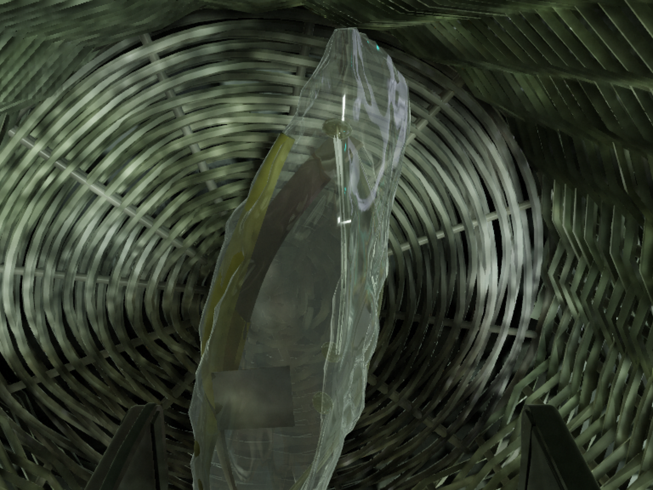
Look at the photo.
Q1. what depth is the wicker basket @ (596, 103) at
In inches, please.
A1. 5.0

Q2. Need the farther of the surface at (643, 168) and the clear plastic package @ (262, 352) from the camera.
A2. clear plastic package @ (262, 352)

Q3. Checking: how far is the surface at (395, 232) from my camera right now? In inches, please.
A3. 8.1

